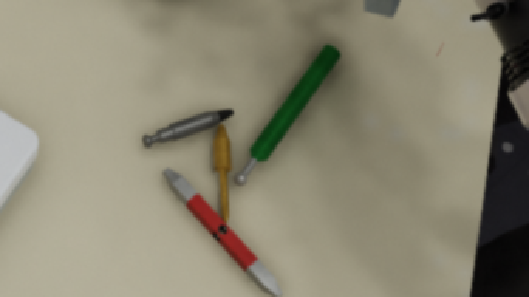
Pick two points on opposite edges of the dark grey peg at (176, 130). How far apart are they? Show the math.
True size ≈ 5.8 cm
Opposite edges: (142, 142), (233, 112)
Size in the image = √((233 - 142)² + (142 - 112)²) = 96 px
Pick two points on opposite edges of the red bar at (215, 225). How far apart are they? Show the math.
True size ≈ 9.5 cm
Opposite edges: (165, 170), (279, 296)
Size in the image = √((279 - 165)² + (296 - 170)²) = 170 px
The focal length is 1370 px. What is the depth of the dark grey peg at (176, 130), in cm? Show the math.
Distance from the camera = focal length × true size / size in the image = 1370 × 5.8 / 96 = 82.8 cm
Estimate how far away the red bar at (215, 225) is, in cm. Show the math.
Distance from the camera = focal length × true size / size in the image = 1370 × 9.5 / 170 = 76.6 cm
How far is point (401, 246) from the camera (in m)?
0.778
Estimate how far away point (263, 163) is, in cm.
79.2
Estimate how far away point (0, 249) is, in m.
0.750
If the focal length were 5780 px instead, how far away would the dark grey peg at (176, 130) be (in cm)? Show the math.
Distance from the camera = focal length × true size / size in the image = 5780 × 5.8 / 96 = 349.2 cm
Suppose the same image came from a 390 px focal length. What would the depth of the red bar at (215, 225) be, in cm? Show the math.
Distance from the camera = focal length × true size / size in the image = 390 × 9.5 / 170 = 21.8 cm
